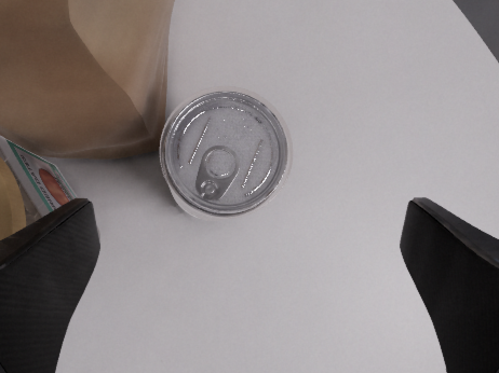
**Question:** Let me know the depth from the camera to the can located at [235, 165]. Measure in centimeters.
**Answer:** 20.8

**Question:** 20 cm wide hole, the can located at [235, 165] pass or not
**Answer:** Yes

